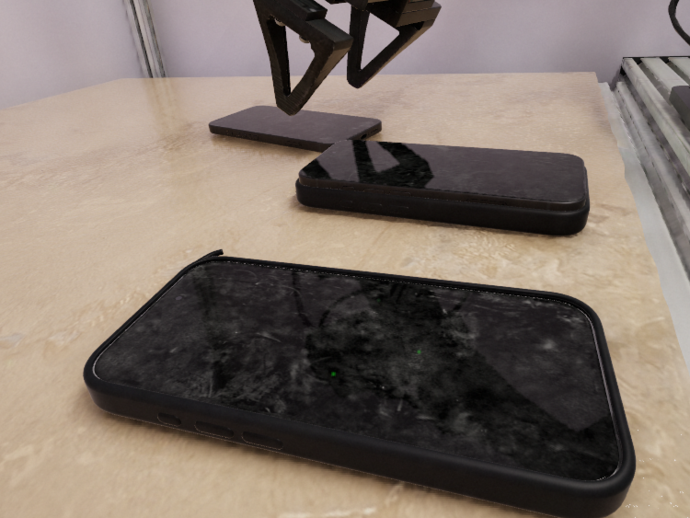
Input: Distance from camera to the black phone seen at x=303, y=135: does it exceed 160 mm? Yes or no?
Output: Yes
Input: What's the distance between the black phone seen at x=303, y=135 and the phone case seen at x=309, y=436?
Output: 290 mm
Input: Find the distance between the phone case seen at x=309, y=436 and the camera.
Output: 117 mm
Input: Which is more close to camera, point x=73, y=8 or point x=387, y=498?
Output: Point x=387, y=498
